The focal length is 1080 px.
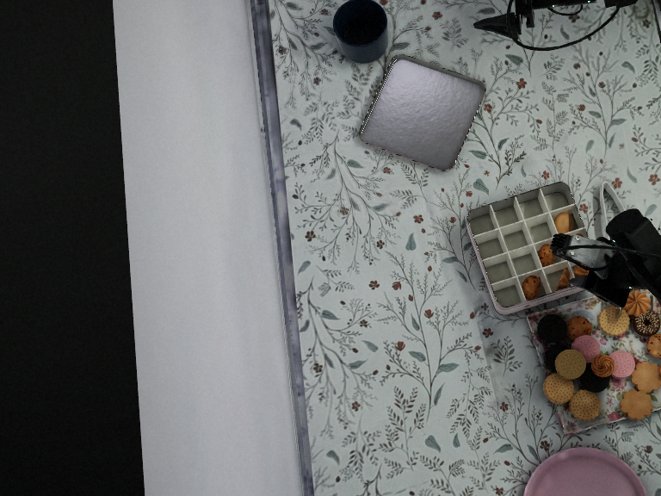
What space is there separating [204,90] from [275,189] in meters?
0.534

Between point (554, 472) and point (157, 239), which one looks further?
point (554, 472)

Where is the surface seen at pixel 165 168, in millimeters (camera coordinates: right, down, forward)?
(-175, -85, 1147)

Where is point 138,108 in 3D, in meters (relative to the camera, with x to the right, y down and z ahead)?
(-0.188, -0.136, 1.059)

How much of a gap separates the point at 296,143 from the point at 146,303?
1.028 metres

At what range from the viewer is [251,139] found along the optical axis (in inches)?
73.45

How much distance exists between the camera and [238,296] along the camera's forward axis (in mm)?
1498

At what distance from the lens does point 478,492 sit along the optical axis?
1.770 meters

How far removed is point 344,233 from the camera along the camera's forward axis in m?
1.921

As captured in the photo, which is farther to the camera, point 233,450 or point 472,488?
point 472,488

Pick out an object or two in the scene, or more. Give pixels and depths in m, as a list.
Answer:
- black round cookie (547, 333): 1.811 m
- yellow round cookie (618, 327): 1.804 m
- dark blue mug (361, 26): 2.026 m
- box lid (447, 102): 1.966 m
- brown cookie (583, 328): 1.810 m
- orange star cookie (642, 306): 1.797 m

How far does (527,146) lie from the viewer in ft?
6.318

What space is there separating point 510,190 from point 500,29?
281 mm

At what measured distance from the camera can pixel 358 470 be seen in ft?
5.914

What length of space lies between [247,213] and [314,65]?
448mm

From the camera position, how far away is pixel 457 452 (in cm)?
179.2

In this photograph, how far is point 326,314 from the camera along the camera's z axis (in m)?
1.884

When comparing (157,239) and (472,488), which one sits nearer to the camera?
(157,239)
